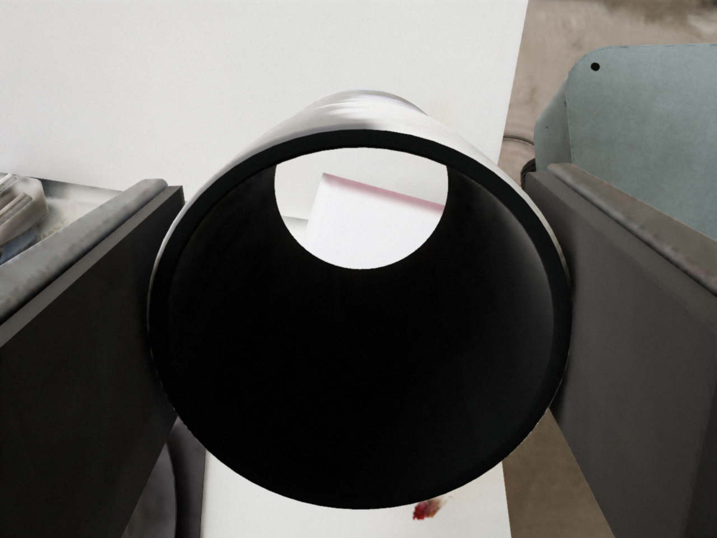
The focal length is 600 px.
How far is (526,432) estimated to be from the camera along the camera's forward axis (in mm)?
76

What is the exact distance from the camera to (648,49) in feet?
2.700

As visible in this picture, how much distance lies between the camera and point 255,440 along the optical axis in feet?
0.271

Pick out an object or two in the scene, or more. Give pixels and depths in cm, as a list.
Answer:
- black tube (443,395): 9.5 cm

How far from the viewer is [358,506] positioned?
0.262 ft

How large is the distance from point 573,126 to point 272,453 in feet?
2.632

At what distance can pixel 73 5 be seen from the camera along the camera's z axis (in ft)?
0.874

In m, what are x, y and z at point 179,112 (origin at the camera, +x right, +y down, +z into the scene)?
(-0.086, -0.075, 0.290)

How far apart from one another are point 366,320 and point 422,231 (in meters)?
0.105

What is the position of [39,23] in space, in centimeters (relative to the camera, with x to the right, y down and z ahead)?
(-14.3, -11.0, 27.1)

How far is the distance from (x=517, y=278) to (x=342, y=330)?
0.045 m

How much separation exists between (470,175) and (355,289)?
0.081 m

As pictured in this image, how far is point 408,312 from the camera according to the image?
0.125 meters

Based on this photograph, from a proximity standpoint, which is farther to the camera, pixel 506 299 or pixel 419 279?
pixel 419 279

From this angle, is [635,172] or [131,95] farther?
[635,172]

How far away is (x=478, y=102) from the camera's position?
0.921 feet

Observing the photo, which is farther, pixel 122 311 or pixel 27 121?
pixel 27 121

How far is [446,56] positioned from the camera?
0.270 metres
